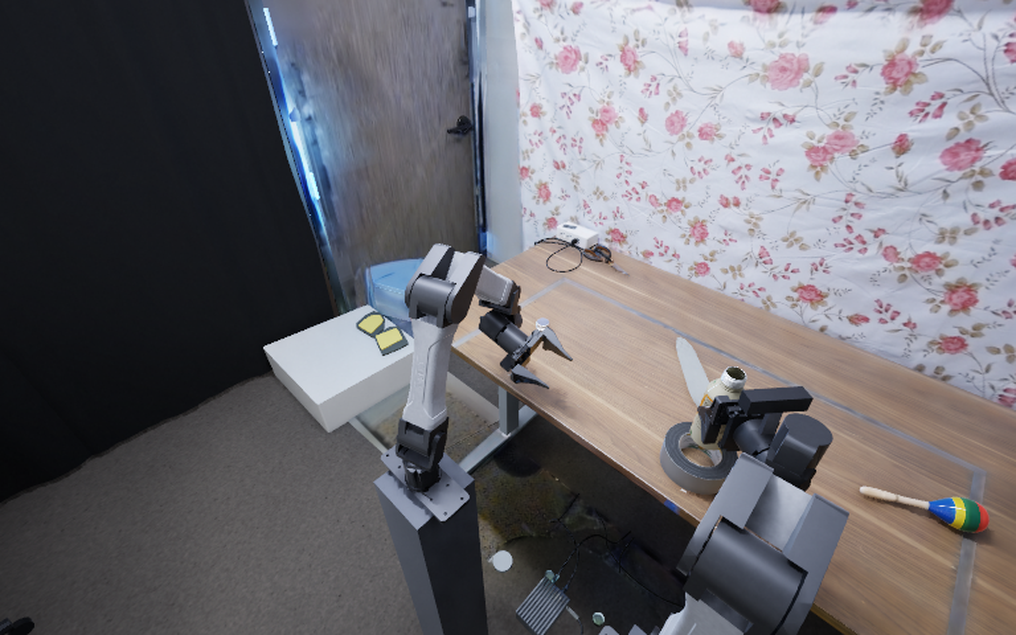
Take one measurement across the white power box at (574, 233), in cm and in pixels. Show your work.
Actual span ~ 15.7 cm
Edge pixels: (557, 227), (597, 243)
Apparent span = sqrt((597 - 557)**2 + (243 - 227)**2) = 43 px
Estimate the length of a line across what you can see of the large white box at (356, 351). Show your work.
Actual span ~ 58.6 cm
Edge pixels: (291, 392), (398, 326)
Apparent span = sqrt((398 - 291)**2 + (392 - 326)**2) = 126 px
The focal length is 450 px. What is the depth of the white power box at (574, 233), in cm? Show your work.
Depth = focal length * actual span / apparent span = 450 * 15.7 / 43 = 164.3 cm
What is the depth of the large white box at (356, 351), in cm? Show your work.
Depth = focal length * actual span / apparent span = 450 * 58.6 / 126 = 209.3 cm
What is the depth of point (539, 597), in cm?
118.6
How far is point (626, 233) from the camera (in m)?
1.548
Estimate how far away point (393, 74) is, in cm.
221.0
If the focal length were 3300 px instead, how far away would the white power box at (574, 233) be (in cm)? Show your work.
Depth = focal length * actual span / apparent span = 3300 * 15.7 / 43 = 1204.9 cm
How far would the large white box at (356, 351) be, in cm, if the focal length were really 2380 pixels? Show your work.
Depth = focal length * actual span / apparent span = 2380 * 58.6 / 126 = 1106.9 cm
